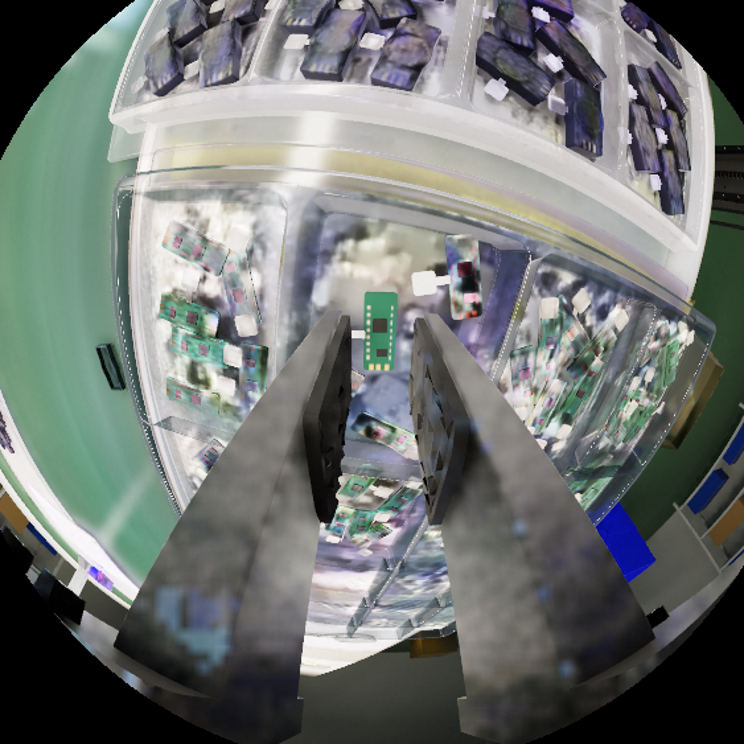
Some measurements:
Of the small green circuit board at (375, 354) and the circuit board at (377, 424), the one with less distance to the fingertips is the small green circuit board.
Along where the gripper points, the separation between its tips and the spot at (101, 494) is five centimetres.
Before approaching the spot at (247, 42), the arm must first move five centimetres left and twelve centimetres up.
